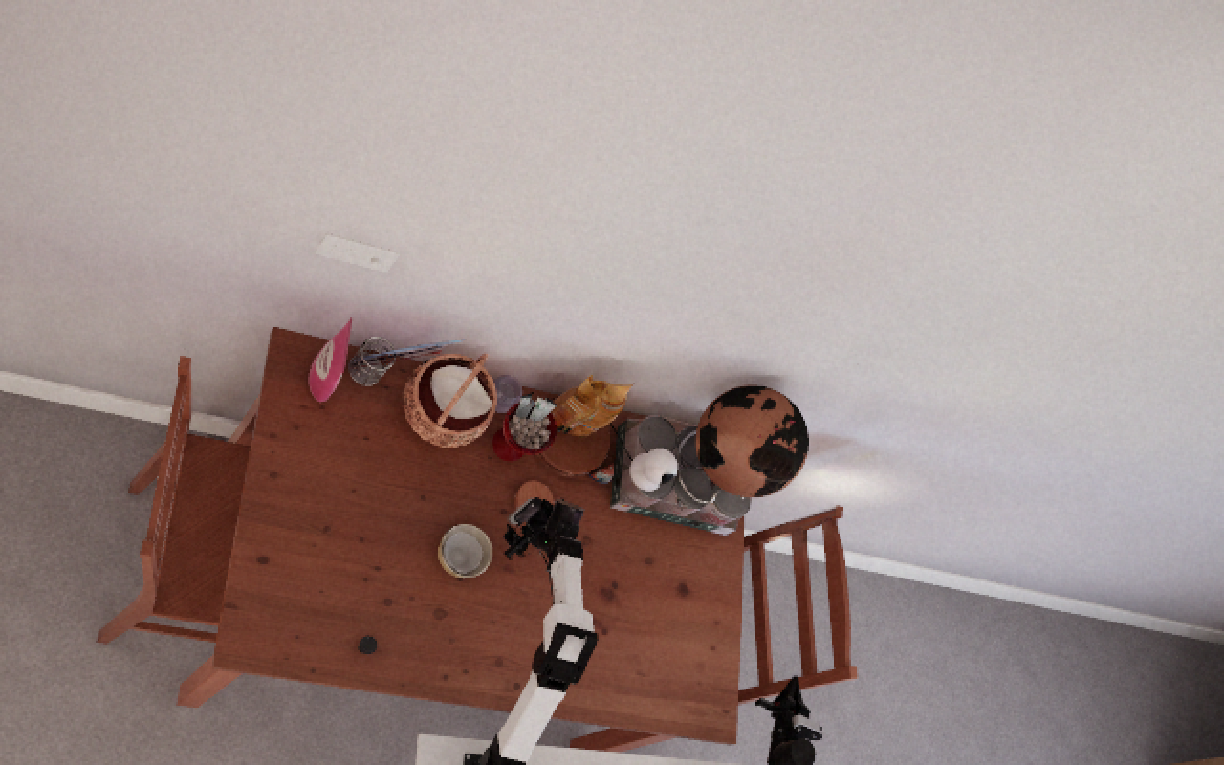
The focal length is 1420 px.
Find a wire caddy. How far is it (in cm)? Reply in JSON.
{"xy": [362, 375], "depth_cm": 310.8}
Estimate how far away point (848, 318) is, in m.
2.852
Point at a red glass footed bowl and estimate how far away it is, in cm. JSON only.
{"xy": [502, 438], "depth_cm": 319.1}
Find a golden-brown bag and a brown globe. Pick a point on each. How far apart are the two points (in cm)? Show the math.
Golden-brown bag: pixel (607, 402), depth: about 309.7 cm
Brown globe: pixel (762, 429), depth: about 302.4 cm
Offset in the image plane: about 33.6 cm
Depth offset = 309.7 - 302.4 = 7.3 cm
Straight-line distance = sqrt(offset in the image plane^2 + depth offset^2) = sqrt(33.6^2 + 7.3^2) = 34.4 cm
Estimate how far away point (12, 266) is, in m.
2.887
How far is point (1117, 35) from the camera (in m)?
1.982
